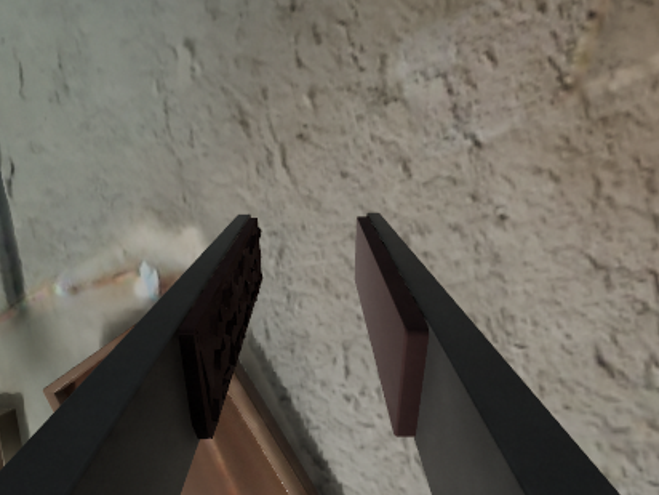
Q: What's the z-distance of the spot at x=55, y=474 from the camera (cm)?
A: It's 2.4cm away.
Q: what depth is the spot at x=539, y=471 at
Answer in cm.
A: 2.6cm or so.
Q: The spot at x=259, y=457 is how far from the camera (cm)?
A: About 22.3cm from the camera.
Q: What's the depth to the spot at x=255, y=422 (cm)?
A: I'd say 21.7cm.
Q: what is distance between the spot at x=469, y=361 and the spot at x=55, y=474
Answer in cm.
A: 3.8cm or so.
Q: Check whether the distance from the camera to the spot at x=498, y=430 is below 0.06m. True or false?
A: true
